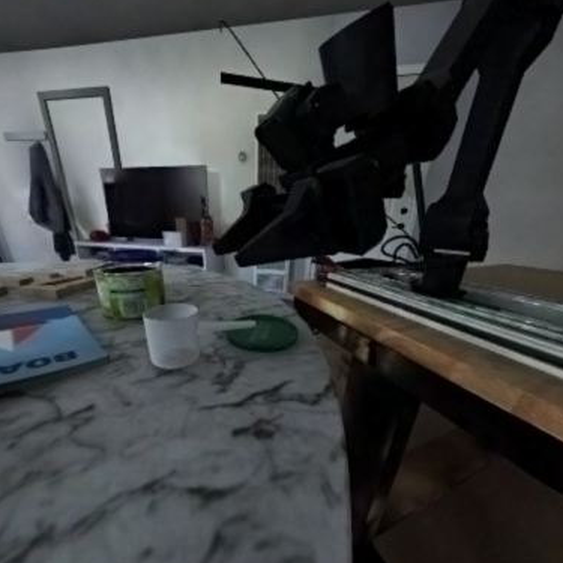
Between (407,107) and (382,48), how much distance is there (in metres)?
0.060

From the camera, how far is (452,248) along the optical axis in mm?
435

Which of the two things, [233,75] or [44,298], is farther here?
[233,75]

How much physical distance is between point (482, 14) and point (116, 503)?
51.4cm

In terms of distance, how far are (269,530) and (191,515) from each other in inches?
1.43

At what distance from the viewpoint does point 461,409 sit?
31.3 centimetres

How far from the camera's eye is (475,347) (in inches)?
13.78

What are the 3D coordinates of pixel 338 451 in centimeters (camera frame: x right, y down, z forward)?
(3.3, 10.4, 13.2)

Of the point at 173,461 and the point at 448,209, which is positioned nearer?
the point at 173,461

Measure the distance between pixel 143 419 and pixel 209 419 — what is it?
0.045 meters

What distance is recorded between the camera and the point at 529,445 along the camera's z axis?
10.15 inches

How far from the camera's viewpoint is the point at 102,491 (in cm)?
9.4

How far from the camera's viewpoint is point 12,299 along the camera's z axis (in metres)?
0.339

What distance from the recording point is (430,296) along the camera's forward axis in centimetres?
45.3

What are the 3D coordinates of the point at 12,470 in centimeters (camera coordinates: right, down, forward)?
(-14.4, 10.1, 9.7)

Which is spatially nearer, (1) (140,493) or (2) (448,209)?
(1) (140,493)

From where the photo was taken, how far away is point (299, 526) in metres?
0.091
